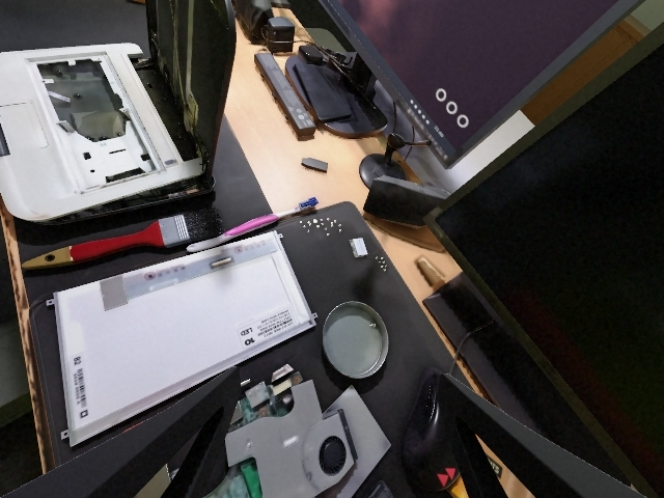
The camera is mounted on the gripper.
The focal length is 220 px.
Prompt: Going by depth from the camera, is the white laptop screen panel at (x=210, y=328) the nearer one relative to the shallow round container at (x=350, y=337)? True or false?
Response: true

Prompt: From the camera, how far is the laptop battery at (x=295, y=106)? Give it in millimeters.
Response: It's about 412 millimeters away.

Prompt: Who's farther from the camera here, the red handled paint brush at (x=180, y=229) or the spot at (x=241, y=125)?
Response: The spot at (x=241, y=125) is more distant.

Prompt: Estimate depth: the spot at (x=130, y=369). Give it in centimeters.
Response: Maybe 21.9 centimeters.

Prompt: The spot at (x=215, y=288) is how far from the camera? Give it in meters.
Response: Its depth is about 0.268 meters.

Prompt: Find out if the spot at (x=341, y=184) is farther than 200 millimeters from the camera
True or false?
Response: true

